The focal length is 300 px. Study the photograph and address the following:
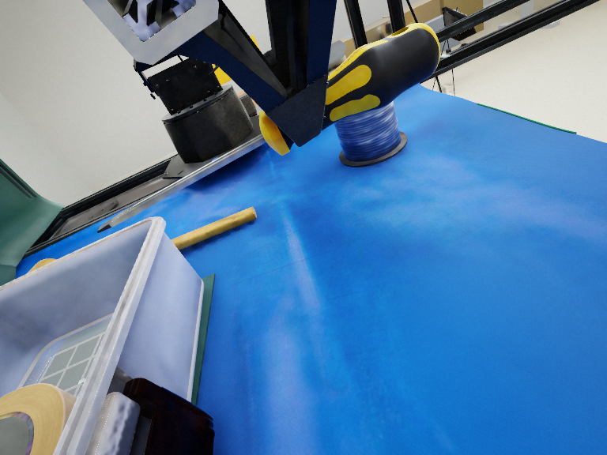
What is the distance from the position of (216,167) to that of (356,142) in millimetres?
213

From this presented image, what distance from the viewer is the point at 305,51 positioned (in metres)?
0.099

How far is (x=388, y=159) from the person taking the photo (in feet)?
1.067

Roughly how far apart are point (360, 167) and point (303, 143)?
20.8 centimetres

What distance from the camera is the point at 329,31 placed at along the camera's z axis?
95mm

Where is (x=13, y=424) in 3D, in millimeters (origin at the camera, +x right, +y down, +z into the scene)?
(-156, 106, 162)

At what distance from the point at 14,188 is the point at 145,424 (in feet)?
2.209

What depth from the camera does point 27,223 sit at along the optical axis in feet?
1.814

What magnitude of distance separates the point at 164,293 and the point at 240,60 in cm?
16.0

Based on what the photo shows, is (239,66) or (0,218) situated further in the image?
(0,218)

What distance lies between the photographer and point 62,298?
257 mm

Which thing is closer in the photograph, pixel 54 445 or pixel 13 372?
pixel 54 445

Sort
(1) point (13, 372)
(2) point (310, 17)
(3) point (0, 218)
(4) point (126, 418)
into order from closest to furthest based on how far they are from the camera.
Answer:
(2) point (310, 17), (4) point (126, 418), (1) point (13, 372), (3) point (0, 218)

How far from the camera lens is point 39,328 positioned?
26.7 cm

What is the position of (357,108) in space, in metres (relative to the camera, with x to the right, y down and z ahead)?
(0.025, -0.055, 0.139)

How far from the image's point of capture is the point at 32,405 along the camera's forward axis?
0.157m

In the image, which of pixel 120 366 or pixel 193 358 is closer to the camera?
pixel 120 366

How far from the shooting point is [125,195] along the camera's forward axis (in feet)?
2.012

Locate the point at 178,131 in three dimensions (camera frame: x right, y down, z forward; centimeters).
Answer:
(-18.4, -14.1, 44.4)

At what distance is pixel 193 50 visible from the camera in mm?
81

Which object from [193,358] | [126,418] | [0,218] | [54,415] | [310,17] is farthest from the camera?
[0,218]

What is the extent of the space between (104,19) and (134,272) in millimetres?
160

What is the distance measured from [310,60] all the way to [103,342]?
145 millimetres
